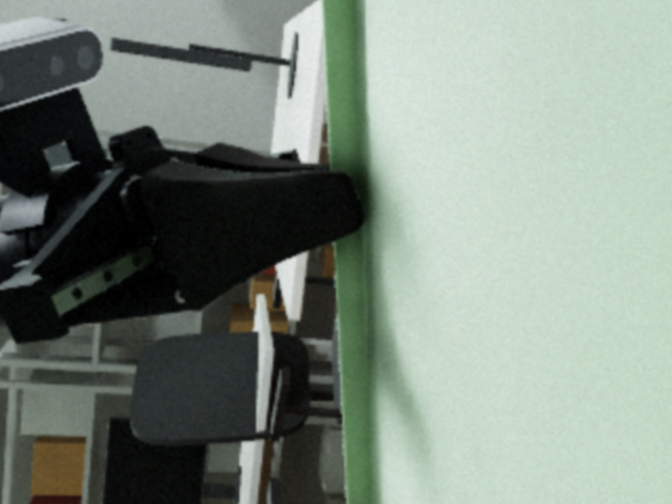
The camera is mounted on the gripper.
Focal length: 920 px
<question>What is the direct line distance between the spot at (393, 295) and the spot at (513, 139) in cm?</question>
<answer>approx. 14.0cm</answer>
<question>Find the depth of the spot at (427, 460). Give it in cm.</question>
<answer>approx. 29.3cm</answer>
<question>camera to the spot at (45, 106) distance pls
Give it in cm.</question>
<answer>approx. 39.6cm</answer>
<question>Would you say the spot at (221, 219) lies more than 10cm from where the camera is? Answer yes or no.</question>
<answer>yes</answer>
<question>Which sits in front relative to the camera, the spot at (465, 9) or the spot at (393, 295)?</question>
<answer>the spot at (465, 9)</answer>
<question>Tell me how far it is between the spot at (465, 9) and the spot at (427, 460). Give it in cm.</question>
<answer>approx. 15.0cm</answer>
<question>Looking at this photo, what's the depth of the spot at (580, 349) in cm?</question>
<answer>approx. 16.0cm</answer>
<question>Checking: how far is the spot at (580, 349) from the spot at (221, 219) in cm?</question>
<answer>approx. 20.7cm</answer>
